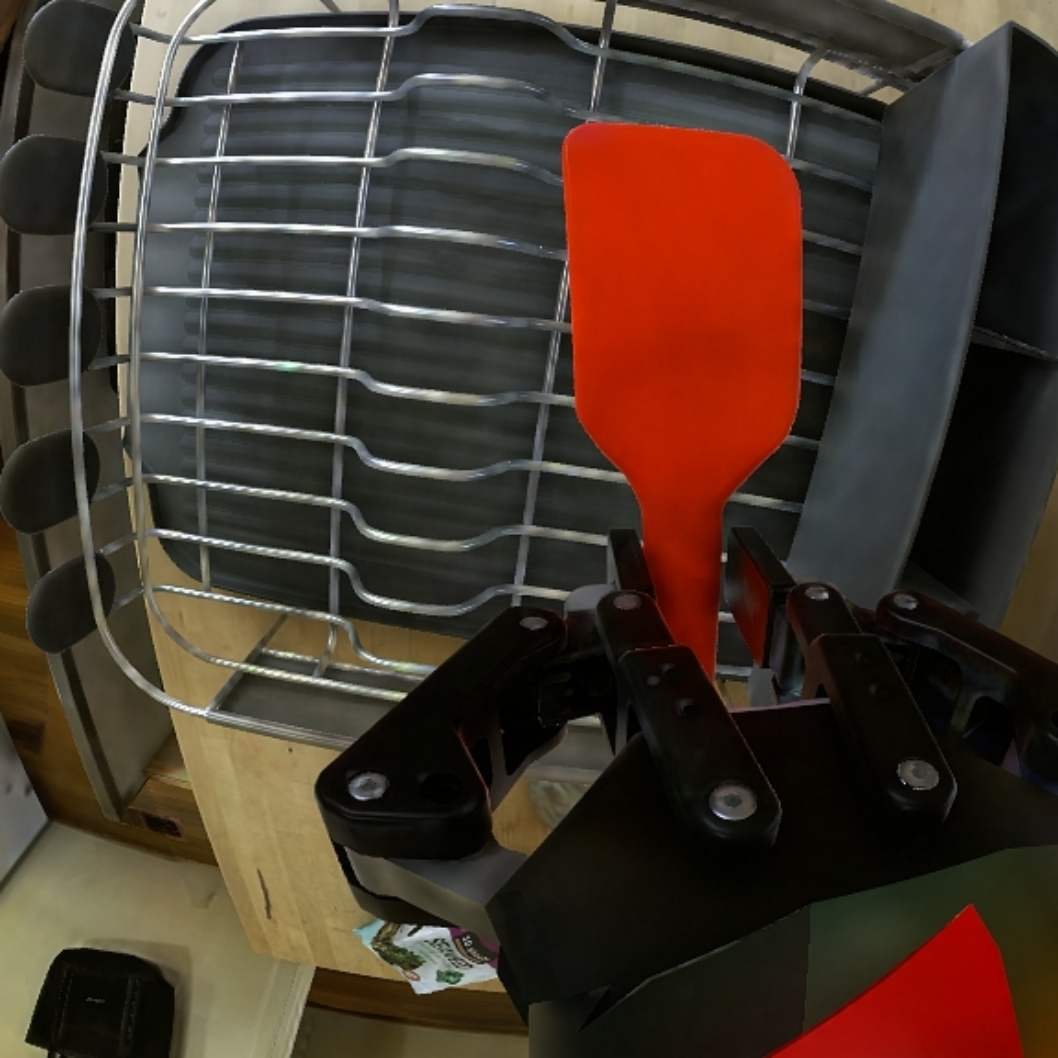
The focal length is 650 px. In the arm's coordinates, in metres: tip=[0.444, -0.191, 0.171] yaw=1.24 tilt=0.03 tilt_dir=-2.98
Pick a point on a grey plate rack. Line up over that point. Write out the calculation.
Grey plate rack: at (52, 471)
Spot straight below the gripper: (628, 440)
Offset right in the image ≈ -0.240 m
Offset up in the image ≈ 0.021 m, ignoring height (the point only appears below the landing spot because of the viewpoint)
Image right, in the arm's axes = (cos(yaw), sin(yaw)) = (cos(1.24), sin(1.24)) = (0.325, 0.946)
Image up, in the arm's axes = (-sin(yaw), cos(yaw)) = (-0.946, 0.325)
Move = offset right × image right + offset up × image up = -0.240 × (0.325, 0.946) + 0.021 × (-0.946, 0.325) = (-0.098, -0.220) m
Target = tip + move = (0.444, -0.191) + (-0.098, -0.220) = (0.346, -0.411) m
Length of the move = √((-0.098)² + (-0.220)²) = 0.241 m
Lined up before the move (within 0.02 m)? 0.241 ≥ 0.02, so no
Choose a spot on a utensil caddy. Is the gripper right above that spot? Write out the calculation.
Utensil caddy: at (1022, 190)
Spot straight below the gripper: (628, 440)
Offset right in the image ≈ 0.148 m
Offset up in the image ≈ 0.121 m
Image right, in the arm's axes = (cos(yaw), sin(yaw)) = (cos(1.24), sin(1.24)) = (0.325, 0.946)
Image up, in the arm's axes = (-sin(yaw), cos(yaw)) = (-0.946, 0.325)
Move = offset right × image right + offset up × image up = 0.148 × (0.325, 0.946) + 0.121 × (-0.946, 0.325) = (-0.066, 0.179) m
Target = tip + move = (0.444, -0.191) + (-0.066, 0.179) = (0.378, -0.012) m
Length of the move = √((-0.066)² + 0.179²) = 0.191 m
Lined up (within 0.02 m)? 0.191 ≥ 0.02, so no
